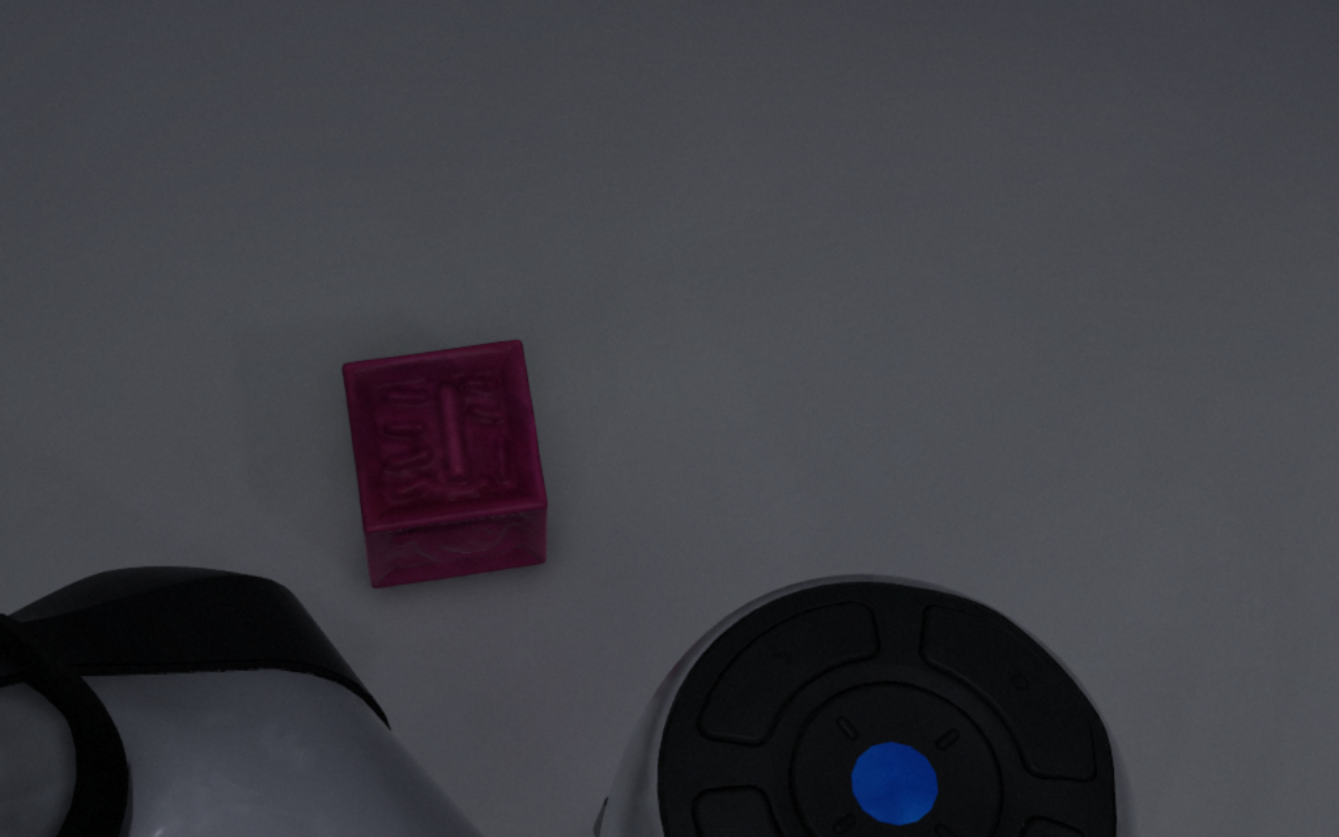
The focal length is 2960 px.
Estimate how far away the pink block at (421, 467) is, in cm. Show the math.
Actual span ≈ 5.3 cm
Opposite edges: (357, 476), (538, 451)
Span in pixels = √((538 − 357)² + (476 − 451)²) = 183 px
Distance = focal length × actual span ÷ span in pixels = 2960 × 5.3 ÷ 183 = 85.7 cm
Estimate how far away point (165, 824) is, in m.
0.454
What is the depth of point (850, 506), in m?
0.915
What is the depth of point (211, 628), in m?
0.479
